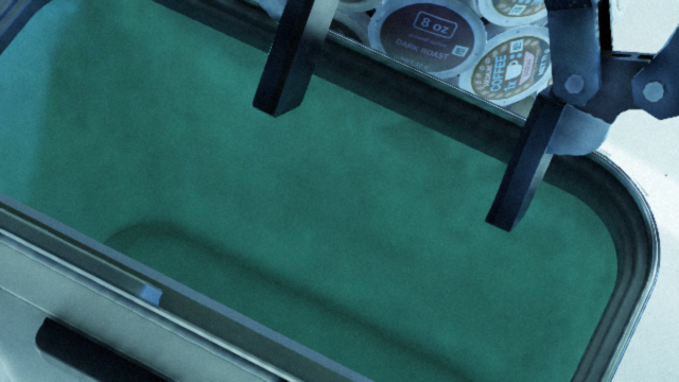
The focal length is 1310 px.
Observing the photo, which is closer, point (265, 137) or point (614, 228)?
point (614, 228)

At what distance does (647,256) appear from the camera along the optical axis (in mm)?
413

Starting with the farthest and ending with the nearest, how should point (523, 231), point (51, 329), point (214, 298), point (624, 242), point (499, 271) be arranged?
point (214, 298) → point (499, 271) → point (523, 231) → point (51, 329) → point (624, 242)

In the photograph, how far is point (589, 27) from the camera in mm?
319

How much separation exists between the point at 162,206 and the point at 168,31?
0.152 metres

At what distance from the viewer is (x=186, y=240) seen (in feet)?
2.100

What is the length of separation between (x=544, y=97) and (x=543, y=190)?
0.123 m

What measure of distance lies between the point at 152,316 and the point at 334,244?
18.3 centimetres

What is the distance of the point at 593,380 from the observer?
0.393 m

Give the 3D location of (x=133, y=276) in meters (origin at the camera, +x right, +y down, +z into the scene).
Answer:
(-0.044, 0.018, 0.279)

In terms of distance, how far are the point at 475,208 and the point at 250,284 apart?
0.177m

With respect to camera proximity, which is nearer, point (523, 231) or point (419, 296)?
point (523, 231)

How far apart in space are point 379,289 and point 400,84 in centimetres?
16.1

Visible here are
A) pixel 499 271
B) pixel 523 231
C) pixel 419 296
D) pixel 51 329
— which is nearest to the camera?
pixel 51 329

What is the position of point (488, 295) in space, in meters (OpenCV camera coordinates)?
(0.061, 0.043, 0.534)

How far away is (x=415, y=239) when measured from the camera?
52.7cm

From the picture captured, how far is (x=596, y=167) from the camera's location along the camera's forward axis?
1.406 ft

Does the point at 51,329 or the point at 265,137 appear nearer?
the point at 51,329

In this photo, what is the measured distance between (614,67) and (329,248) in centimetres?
26.6

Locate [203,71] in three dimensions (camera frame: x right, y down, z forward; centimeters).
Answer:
(-5.2, -4.6, 50.2)

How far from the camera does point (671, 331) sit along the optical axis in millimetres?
629

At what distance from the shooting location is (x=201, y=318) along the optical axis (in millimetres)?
279

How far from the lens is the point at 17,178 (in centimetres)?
52.0
